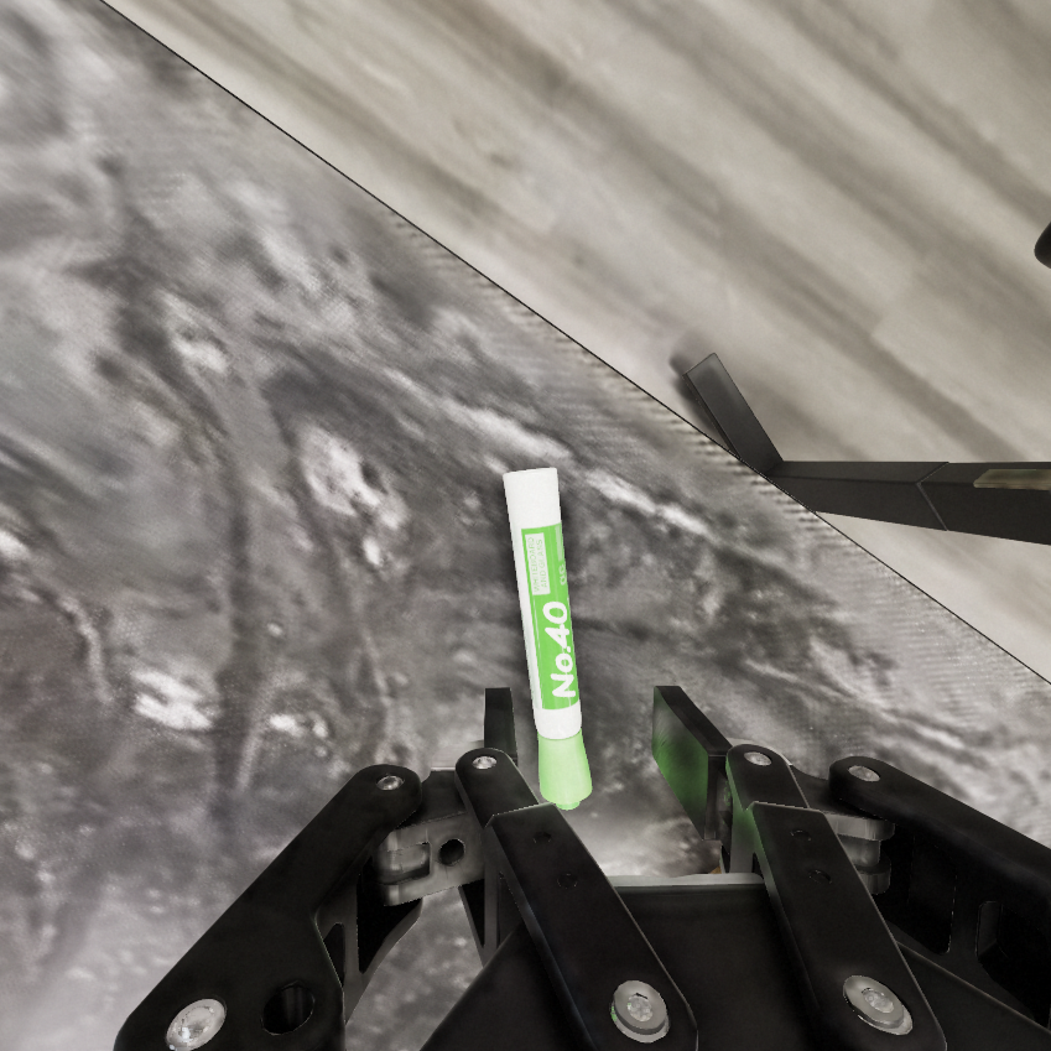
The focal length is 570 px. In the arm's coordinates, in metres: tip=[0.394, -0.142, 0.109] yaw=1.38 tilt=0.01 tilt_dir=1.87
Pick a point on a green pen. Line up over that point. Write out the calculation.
Green pen: at (552, 703)
Spot straight below the gripper: (561, 678)
Gap right in the picture ≈ -0.002 m
Gap up in the picture ≈ -0.009 m
Picture right, in the arm's axes = (cos(yaw), sin(yaw)) = (cos(1.38), sin(1.38)) = (0.190, 0.982)
Picture up, in the arm's axes = (-sin(yaw), cos(yaw)) = (-0.982, 0.190)
Move = gap right × picture right + gap up × picture up = -0.002 × (0.190, 0.982) + (-0.009) × (-0.982, 0.190) = (0.008, -0.004) m
Target = tip + move = (0.394, -0.142) + (0.008, -0.004) = (0.402, -0.146) m
Distance to move = √(0.008² + (-0.004)²) = 0.009 m
Lined up before moving (within 0.02 m)? 0.009 < 0.02, so yes
